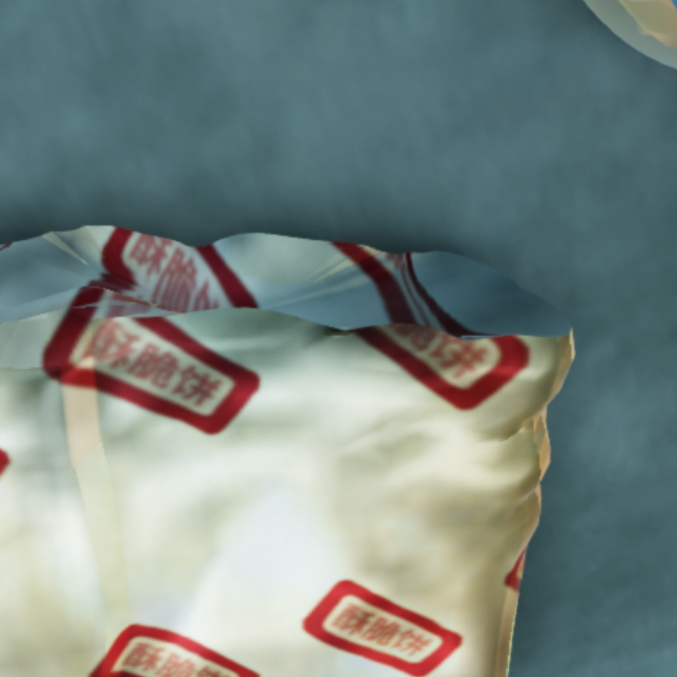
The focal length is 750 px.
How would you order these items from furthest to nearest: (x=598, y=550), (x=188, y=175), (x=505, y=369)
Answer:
(x=598, y=550) > (x=188, y=175) > (x=505, y=369)

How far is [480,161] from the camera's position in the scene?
93mm

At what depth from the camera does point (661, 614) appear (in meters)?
0.128

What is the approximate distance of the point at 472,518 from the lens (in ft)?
0.253

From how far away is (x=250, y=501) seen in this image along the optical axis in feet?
0.257

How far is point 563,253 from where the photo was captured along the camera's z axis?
99 millimetres

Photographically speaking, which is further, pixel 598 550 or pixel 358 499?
pixel 598 550

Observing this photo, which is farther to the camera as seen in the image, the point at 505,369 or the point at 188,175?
the point at 188,175

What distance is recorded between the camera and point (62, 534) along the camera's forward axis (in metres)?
0.069

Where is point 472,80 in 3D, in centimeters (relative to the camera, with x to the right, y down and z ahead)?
(1.5, -2.9, 8.9)

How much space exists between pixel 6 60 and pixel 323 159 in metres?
0.037

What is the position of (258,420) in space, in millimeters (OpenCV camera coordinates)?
(-8, 8, 73)

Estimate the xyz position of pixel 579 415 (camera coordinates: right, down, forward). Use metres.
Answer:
(0.034, 0.011, 0.110)

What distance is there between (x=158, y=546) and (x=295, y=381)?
24mm

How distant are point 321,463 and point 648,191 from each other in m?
0.053

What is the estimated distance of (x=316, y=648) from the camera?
8.4 cm

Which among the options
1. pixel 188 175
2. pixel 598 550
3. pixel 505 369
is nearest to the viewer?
pixel 505 369

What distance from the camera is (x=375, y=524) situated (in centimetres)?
7.7

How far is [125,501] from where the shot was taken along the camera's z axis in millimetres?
73

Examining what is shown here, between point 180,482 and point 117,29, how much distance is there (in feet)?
0.163

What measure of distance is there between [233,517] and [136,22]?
0.055 meters

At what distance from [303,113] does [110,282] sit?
2.9cm
